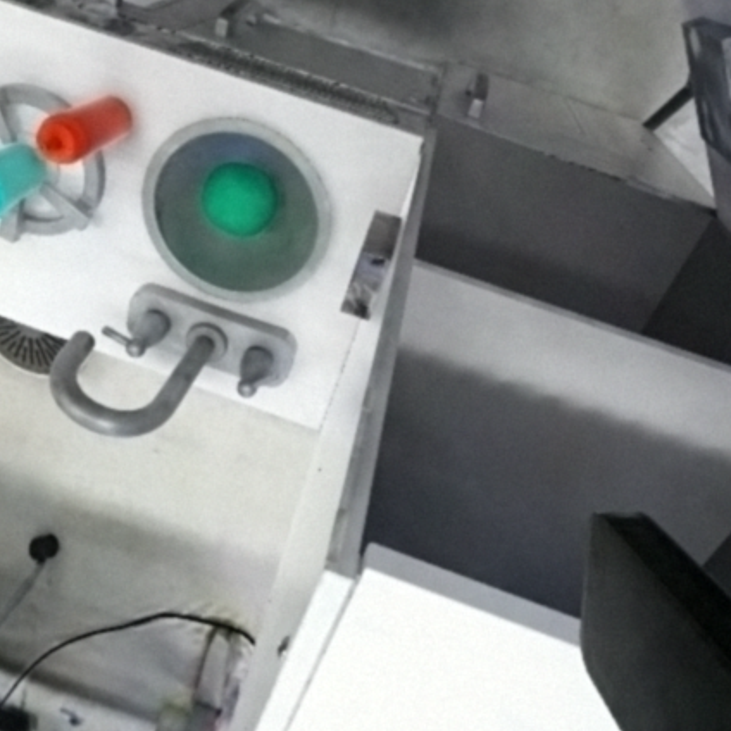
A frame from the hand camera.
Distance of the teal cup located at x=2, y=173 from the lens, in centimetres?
I'd estimate 47.0 cm.
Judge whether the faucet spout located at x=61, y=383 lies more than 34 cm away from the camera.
Yes.
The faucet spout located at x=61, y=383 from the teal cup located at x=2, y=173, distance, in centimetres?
My estimate is 16.7 cm.
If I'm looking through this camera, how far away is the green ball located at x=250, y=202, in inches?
Looks like 21.4 in.
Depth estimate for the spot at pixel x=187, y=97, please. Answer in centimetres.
It's roughly 49.1 cm from the lens.
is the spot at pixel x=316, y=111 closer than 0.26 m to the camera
No.
